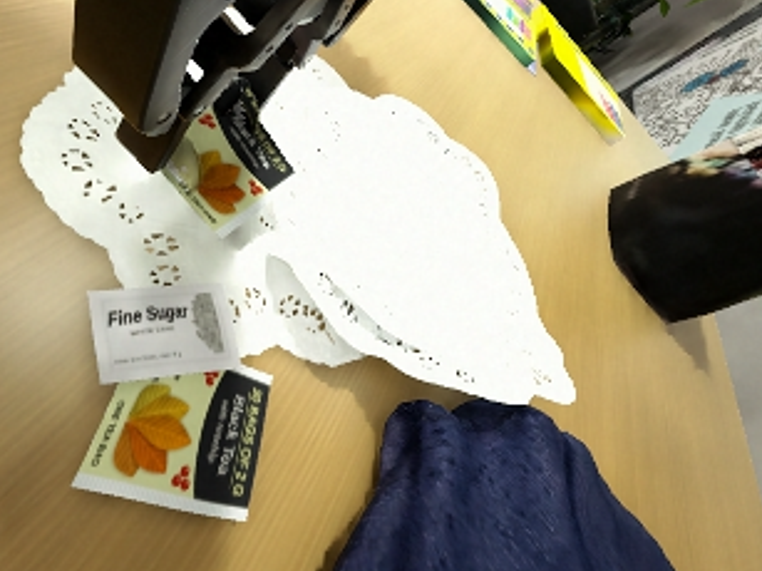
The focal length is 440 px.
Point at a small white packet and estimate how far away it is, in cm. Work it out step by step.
Position in the image: (167, 348)
Endpoints: (94, 338), (230, 322)
Span in the image = √((230 − 94)² + (338 − 322)²) = 137 px
Actual span ≈ 5.5 cm
Depth = focal length × actual span ÷ span in the image = 440 × 5.5 ÷ 137 = 17.7 cm
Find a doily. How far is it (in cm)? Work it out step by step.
Position in the image: (457, 323)
Endpoints: (301, 124), (563, 366)
Span in the image = √((563 − 301)² + (366 − 124)²) = 357 px
Actual span ≈ 23.6 cm
Depth = focal length × actual span ÷ span in the image = 440 × 23.6 ÷ 357 = 29.1 cm
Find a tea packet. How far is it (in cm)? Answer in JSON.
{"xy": [222, 162], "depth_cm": 19.4}
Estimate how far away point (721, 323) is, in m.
0.693
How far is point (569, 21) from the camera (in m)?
1.200
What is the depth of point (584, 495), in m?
0.212
